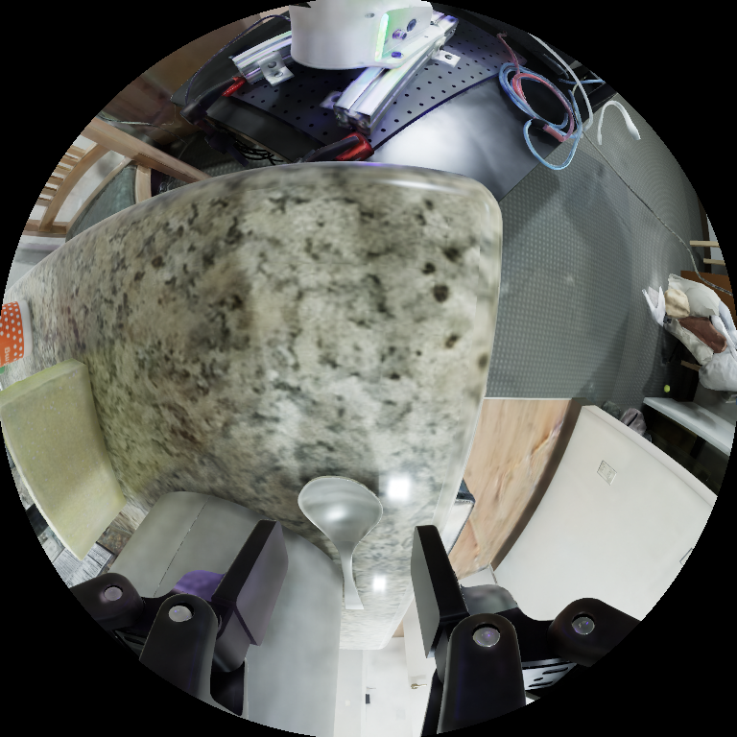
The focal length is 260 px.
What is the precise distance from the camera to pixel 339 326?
8.0 centimetres

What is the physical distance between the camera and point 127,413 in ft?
0.298

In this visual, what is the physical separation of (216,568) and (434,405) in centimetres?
11.0

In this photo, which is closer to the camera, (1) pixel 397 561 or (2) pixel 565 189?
(1) pixel 397 561

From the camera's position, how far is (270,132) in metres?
0.224

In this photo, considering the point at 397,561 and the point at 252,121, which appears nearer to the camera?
the point at 397,561

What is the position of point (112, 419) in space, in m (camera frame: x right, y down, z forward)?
(-0.147, 0.029, 0.093)

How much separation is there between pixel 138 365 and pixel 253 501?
0.277 ft

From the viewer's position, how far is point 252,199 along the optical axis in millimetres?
67

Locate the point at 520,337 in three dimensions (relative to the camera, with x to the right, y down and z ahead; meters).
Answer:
(0.714, -0.146, 1.053)

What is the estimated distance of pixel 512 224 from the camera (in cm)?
90.0

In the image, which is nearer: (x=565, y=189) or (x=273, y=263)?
(x=273, y=263)

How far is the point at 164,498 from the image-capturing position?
0.100 metres

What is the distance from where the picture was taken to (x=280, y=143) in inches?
9.10

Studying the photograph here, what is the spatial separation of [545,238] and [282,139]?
1220 mm

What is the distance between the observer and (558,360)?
1.086 m

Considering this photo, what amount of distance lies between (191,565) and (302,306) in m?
0.112
